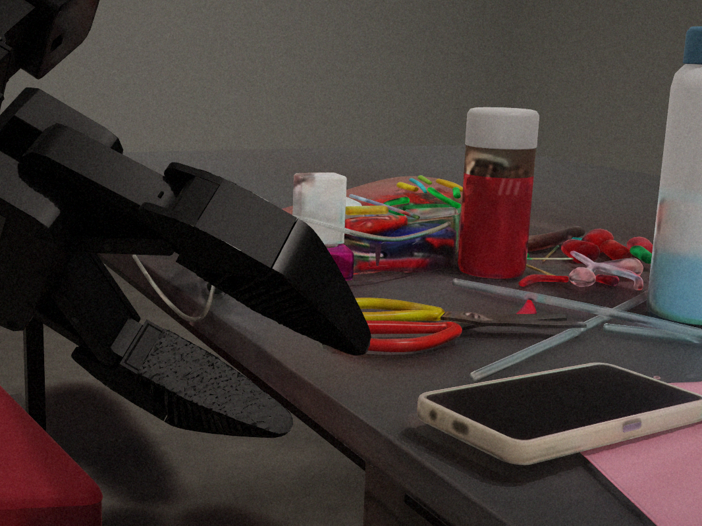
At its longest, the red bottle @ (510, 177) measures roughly 123 mm.
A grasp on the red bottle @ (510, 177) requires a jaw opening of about 65 mm.
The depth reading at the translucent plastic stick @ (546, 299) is 807 mm.
